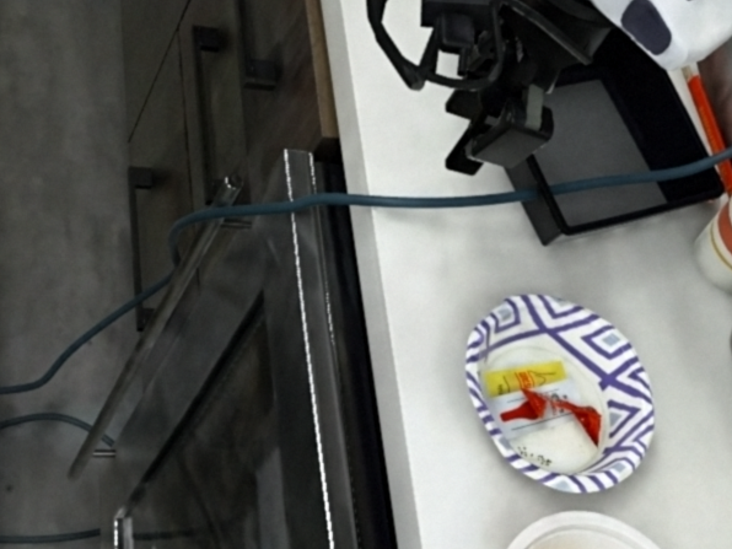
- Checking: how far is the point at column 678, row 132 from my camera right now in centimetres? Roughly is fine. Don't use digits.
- One hundred eighteen centimetres
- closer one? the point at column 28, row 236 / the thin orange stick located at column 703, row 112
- The thin orange stick located at column 703, row 112
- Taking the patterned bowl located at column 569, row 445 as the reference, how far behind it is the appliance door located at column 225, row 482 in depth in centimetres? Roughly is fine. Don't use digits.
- Twenty-three centimetres
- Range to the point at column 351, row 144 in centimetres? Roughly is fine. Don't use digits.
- One hundred thirteen centimetres
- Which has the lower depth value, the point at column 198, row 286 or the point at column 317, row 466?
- The point at column 317, row 466
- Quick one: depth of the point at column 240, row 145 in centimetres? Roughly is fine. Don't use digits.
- One hundred forty-five centimetres
